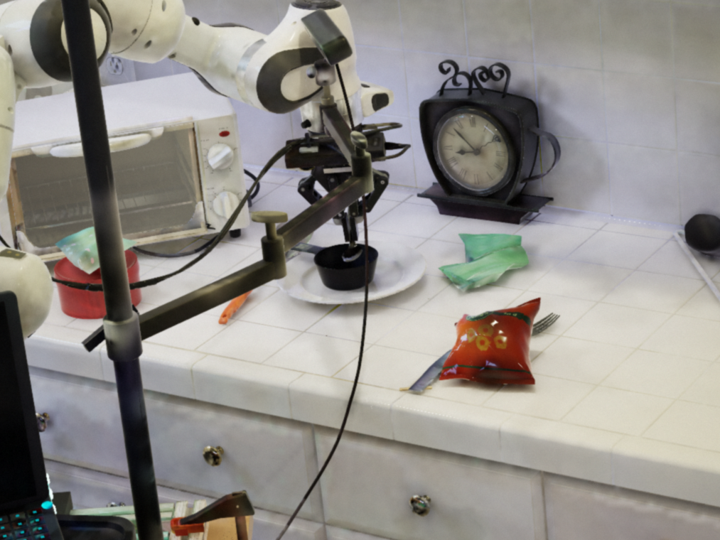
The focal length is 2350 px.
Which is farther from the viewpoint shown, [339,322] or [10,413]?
[339,322]

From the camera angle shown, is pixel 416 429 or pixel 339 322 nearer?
pixel 416 429

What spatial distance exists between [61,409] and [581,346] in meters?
0.759

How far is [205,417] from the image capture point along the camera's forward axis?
10.411ft

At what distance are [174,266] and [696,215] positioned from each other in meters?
0.760

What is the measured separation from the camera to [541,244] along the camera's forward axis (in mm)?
3391

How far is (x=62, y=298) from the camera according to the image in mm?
3321

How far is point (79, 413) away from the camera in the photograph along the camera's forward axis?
330.5cm

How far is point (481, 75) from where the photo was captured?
11.214 feet

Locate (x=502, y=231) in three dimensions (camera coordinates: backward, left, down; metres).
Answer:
(-3.450, -0.209, -0.057)

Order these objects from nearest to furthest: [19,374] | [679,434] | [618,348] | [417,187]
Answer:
[19,374]
[679,434]
[618,348]
[417,187]

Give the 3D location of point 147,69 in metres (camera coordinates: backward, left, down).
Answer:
(-3.824, 0.345, -0.325)

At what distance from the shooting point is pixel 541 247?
133.11 inches

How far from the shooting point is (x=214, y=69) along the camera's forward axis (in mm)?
3165

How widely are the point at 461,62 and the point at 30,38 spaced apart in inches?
34.66

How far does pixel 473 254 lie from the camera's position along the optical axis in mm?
3359

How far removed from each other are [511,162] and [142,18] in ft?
2.361
